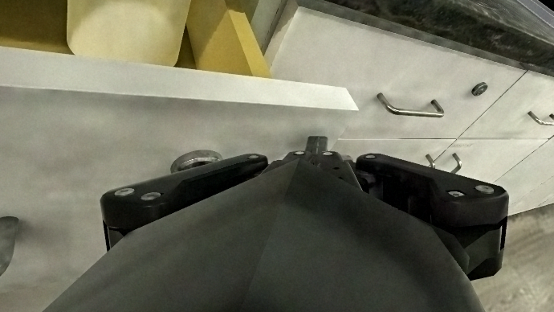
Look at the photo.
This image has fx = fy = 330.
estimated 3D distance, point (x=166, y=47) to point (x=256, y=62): 4 in.
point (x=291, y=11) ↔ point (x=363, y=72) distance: 4 in.
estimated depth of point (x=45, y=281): 9 in.
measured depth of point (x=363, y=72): 13 in.
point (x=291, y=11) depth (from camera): 10 in.
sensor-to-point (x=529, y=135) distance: 25 in.
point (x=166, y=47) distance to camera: 11 in.
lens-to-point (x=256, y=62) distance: 8 in.
